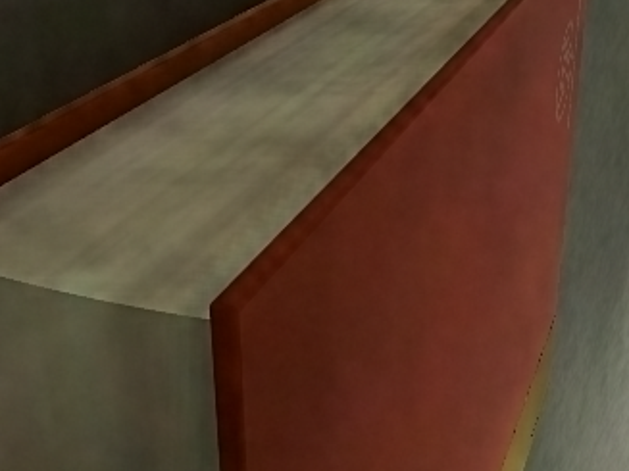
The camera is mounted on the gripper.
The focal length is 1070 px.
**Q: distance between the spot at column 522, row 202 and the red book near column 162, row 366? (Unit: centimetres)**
approx 15.4 centimetres

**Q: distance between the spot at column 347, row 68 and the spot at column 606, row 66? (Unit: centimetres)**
approx 28.4 centimetres

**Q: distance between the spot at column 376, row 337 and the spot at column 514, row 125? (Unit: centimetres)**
approx 9.4 centimetres

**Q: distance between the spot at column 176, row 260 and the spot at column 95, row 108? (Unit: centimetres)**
approx 3.9 centimetres

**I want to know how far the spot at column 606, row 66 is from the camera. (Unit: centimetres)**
Approximately 43.2 centimetres.

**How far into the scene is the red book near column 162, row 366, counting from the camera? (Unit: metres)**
Roughly 0.102 metres.

